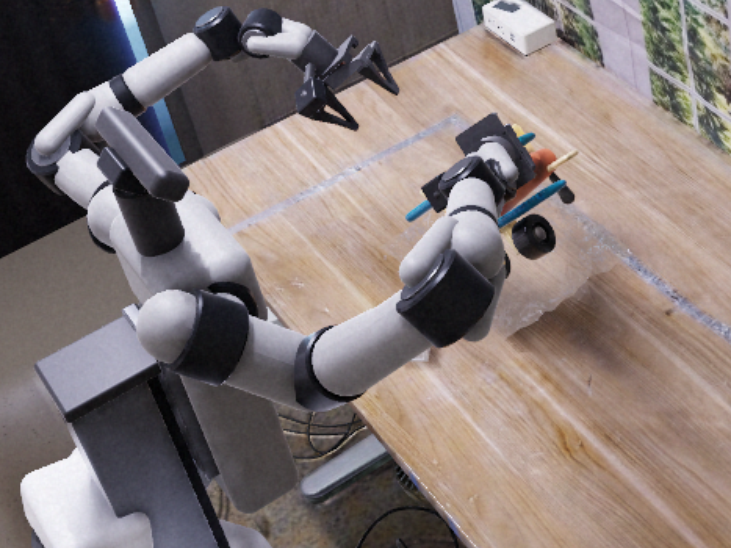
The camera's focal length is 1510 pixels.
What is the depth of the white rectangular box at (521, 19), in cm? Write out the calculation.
Physical size ≈ 8.2 cm
Edge pixels: (506, 41), (532, 5)
Size in pixels = √((532 − 506)² + (41 − 5)²) = 44 px
Depth = focal length × physical size ÷ size in pixels = 1510 × 8.2 ÷ 44 = 281.4 cm
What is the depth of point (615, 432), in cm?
203.7
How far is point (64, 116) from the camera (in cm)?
211.1
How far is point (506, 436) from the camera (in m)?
2.064
